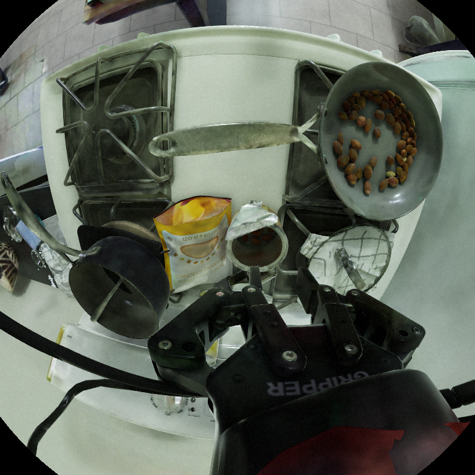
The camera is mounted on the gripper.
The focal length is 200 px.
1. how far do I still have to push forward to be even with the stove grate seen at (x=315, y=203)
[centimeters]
15.2 centimeters
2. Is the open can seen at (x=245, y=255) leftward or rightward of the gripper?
left
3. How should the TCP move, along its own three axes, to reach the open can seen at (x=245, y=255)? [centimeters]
2.2 centimeters left, 3.6 centimeters down, 15.7 centimeters forward
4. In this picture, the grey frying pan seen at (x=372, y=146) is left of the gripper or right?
right
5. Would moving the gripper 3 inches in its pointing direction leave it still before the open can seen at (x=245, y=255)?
yes
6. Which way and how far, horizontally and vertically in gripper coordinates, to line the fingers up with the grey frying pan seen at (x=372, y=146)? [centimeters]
14.9 centimeters right, 13.8 centimeters up
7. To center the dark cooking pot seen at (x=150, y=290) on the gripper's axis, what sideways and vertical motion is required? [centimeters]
14.9 centimeters left, 5.7 centimeters down
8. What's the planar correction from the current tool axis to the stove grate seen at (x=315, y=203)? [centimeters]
8.5 centimeters right, 5.0 centimeters up
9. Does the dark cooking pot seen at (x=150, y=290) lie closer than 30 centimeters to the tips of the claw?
yes
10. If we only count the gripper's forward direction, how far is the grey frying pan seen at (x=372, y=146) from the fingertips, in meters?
0.094 meters
